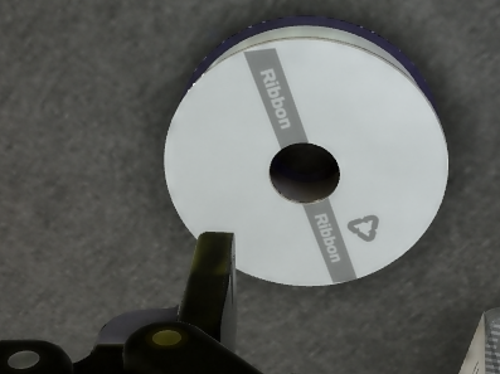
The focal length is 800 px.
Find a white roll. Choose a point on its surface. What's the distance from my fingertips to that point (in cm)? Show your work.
Where the fingertips would meet: pixel (446, 253), depth ≈ 17.0 cm
White roll: pixel (350, 81), depth ≈ 21.9 cm
Forward = object depth - fingertip depth = 21.9 - 17.0 = 4.9 cm
Right of the fingertips ≈ -1.7 cm
Down from the fingertips ≈ -4.4 cm
Distance = √(forward² + right² + down²) = √(4.9² + (-1.7)² + (-4.4)²) = 6.8 cm
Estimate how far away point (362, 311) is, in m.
0.287
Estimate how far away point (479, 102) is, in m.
0.241
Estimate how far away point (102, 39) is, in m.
0.238
